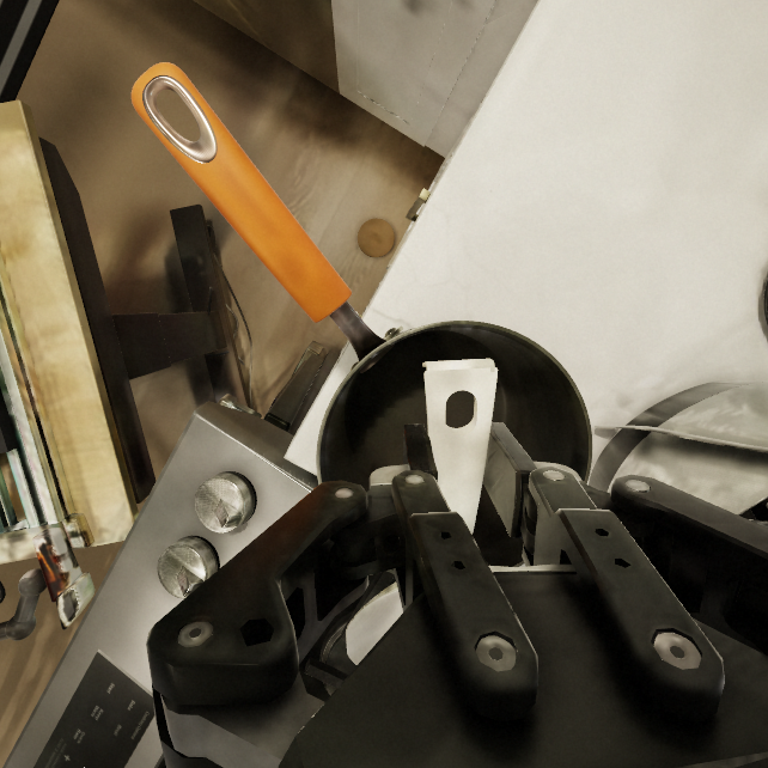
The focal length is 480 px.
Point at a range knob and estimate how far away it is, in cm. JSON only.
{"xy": [232, 494], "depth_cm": 40.0}
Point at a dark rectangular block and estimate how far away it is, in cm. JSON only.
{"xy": [310, 366], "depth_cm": 91.5}
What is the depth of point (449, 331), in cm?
38.5
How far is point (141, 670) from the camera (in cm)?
44.7
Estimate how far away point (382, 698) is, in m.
0.07
